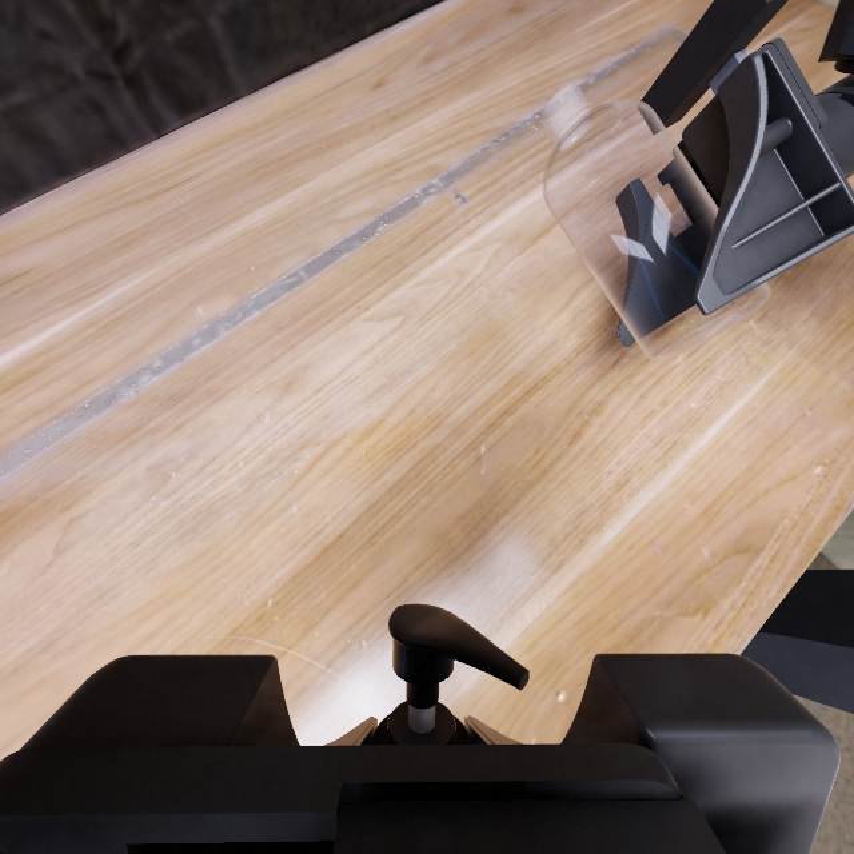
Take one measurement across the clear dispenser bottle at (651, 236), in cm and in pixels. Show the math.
Actual span ≈ 16.8 cm
Opposite edges: (557, 92), (716, 335)
Span in pixels = √((716 - 557)² + (335 - 92)²) = 290 px
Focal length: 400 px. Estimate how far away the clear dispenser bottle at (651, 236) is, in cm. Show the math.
Distance from the camera = focal length × actual span / span in pixels = 400 × 16.8 / 290 = 23.2 cm
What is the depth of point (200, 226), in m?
0.407
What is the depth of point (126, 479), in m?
0.314
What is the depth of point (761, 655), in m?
0.671
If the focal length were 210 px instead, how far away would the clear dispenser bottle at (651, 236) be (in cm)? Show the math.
Distance from the camera = focal length × actual span / span in pixels = 210 × 16.8 / 290 = 12.2 cm
